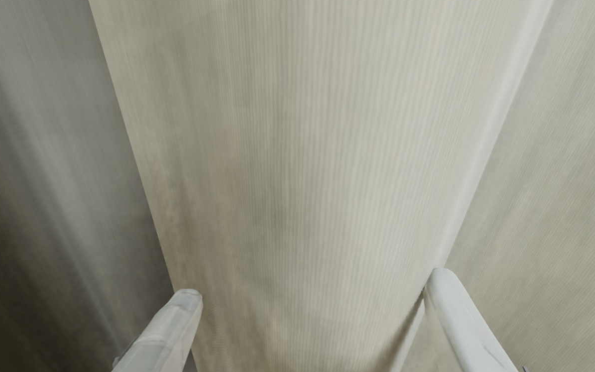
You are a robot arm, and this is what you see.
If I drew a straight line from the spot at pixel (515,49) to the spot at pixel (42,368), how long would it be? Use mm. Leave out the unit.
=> 459
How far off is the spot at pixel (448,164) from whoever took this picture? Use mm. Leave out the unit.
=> 69
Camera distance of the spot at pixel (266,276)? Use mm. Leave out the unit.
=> 100
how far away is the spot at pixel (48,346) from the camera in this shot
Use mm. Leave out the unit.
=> 354
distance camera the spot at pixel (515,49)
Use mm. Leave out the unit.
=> 70
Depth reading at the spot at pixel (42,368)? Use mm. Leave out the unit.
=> 343
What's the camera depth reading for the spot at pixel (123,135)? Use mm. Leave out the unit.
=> 241
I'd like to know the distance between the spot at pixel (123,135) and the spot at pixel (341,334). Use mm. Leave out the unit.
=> 215
